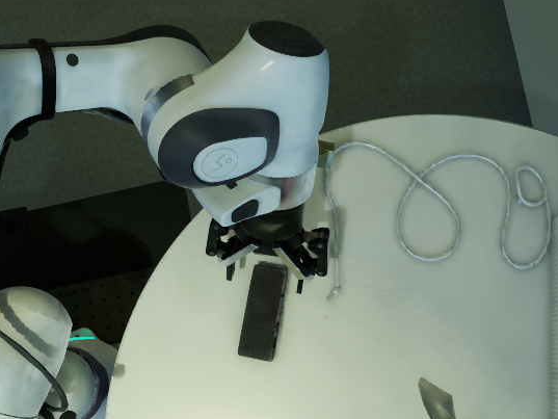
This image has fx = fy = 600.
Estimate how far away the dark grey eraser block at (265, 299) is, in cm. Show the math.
Physical size: about 12.6 cm
Opposite edges: (255, 358), (271, 266)
Size in pixels = sqrt((271 - 255)^2 + (358 - 266)^2) = 93 px
Depth = focal length * physical size / size in pixels = 600 * 12.6 / 93 = 81.3 cm
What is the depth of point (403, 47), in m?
2.070
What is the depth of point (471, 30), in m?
2.060
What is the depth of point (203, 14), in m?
2.168
